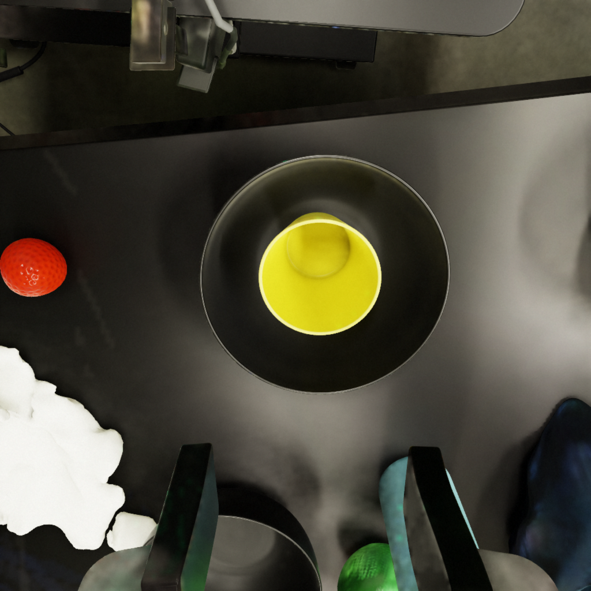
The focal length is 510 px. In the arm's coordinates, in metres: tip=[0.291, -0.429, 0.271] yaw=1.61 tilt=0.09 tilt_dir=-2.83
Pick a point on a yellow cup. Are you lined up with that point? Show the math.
Yellow cup: at (328, 285)
Going straight down, the gripper lands at: (309, 227)
Offset right in the image ≈ 0.015 m
Offset up in the image ≈ -0.043 m
Image right, in the arm's axes = (cos(yaw), sin(yaw)) = (cos(1.61), sin(1.61)) = (-0.039, 0.999)
Image up, in the arm's axes = (-sin(yaw), cos(yaw)) = (-0.999, -0.039)
Move = offset right * image right + offset up * image up = 0.015 * (-0.039, 0.999) + (-0.043) * (-0.999, -0.039) = (0.042, 0.017) m
New position = tip + move = (0.291, -0.429) + (0.042, 0.017) = (0.333, -0.412) m
Distance to move = sqrt(0.042^2 + 0.017^2) = 0.045 m
Lined up (within 0.02 m)? 0.045 >= 0.02, so no
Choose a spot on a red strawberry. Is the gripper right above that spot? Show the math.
Red strawberry: at (37, 268)
Going straight down, the gripper lands at: (309, 227)
Offset right in the image ≈ -0.200 m
Offset up in the image ≈ -0.024 m
Image right, in the arm's axes = (cos(yaw), sin(yaw)) = (cos(1.61), sin(1.61)) = (-0.039, 0.999)
Image up, in the arm's axes = (-sin(yaw), cos(yaw)) = (-0.999, -0.039)
Move = offset right * image right + offset up * image up = -0.200 * (-0.039, 0.999) + (-0.024) * (-0.999, -0.039) = (0.032, -0.199) m
New position = tip + move = (0.291, -0.429) + (0.032, -0.199) = (0.323, -0.628) m
Distance to move = sqrt(0.032^2 + (-0.199)^2) = 0.202 m
Lined up (within 0.02 m)? 0.202 >= 0.02, so no
